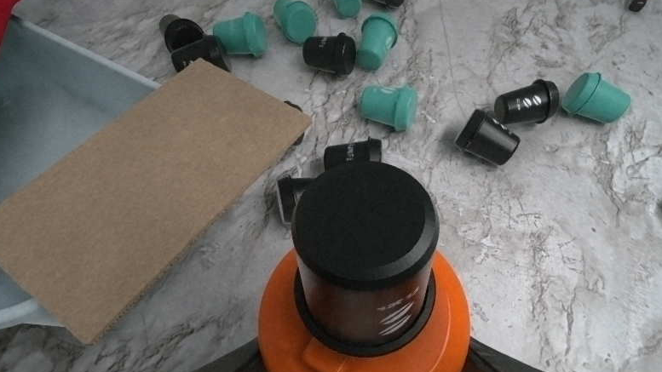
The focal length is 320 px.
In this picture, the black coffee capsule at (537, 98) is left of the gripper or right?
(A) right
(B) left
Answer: A
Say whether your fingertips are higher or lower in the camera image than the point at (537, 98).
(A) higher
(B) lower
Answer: B
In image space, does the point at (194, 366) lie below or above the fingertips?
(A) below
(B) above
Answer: A
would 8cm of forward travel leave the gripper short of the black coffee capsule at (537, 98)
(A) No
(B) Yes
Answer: B
